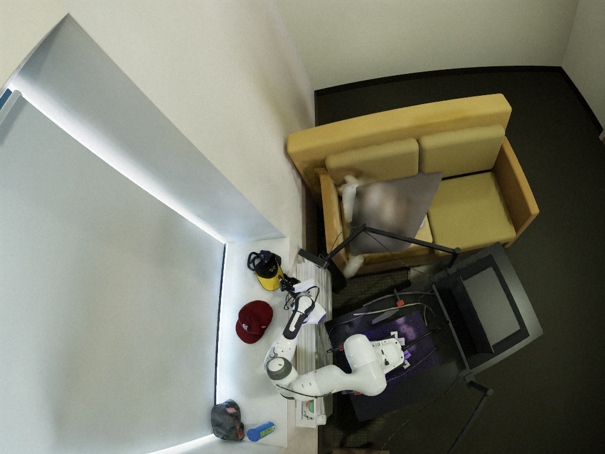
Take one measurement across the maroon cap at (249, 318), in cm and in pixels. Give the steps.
Real span ≈ 18.1 cm
Edges: (238, 312), (266, 328)
Span in the image = sqrt((266 - 238)^2 + (328 - 312)^2) = 32 px
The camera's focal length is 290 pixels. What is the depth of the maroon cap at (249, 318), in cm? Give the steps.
Distance from the camera = focal length * real span / span in the image = 290 * 18.1 / 32 = 164.0 cm
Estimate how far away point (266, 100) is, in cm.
171.2
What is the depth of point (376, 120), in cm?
170.7
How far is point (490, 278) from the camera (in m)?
1.232
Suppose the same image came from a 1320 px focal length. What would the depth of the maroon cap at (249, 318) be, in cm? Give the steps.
Distance from the camera = focal length * real span / span in the image = 1320 * 18.1 / 32 = 746.6 cm
